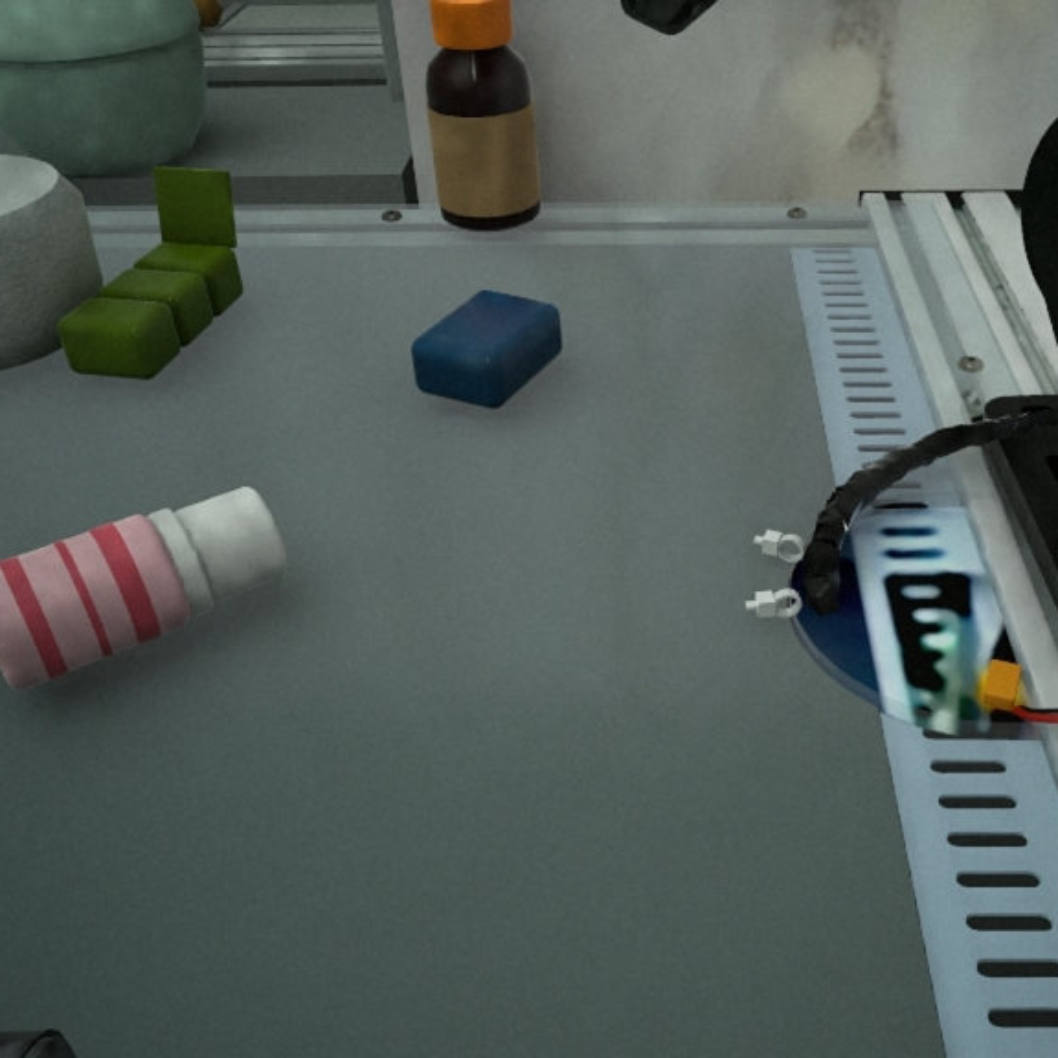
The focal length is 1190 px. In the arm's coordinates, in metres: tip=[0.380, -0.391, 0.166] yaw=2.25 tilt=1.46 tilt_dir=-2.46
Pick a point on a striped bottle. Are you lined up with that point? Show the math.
Striped bottle: at (125, 566)
Where the gripper would land if it went straight down: below the picture
Gap right in the picture ≈ -0.123 m
Gap up in the picture ≈ 0.187 m
Picture right, in the arm's axes = (cos(yaw), sin(yaw)) = (cos(2.25), sin(2.25)) = (-0.628, 0.778)
Picture up, in the arm's axes = (-sin(yaw), cos(yaw)) = (-0.778, -0.628)
Move = gap right × picture right + gap up × picture up = -0.123 × (-0.628, 0.778) + 0.187 × (-0.778, -0.628) = (-0.068, -0.213) m
Goal = tip + move = (0.380, -0.391) + (-0.068, -0.213) = (0.312, -0.604) m
Distance to move = √((-0.068)² + (-0.213)²) = 0.224 m
Lined up (within 0.02 m)? 0.224 ≥ 0.02, so no
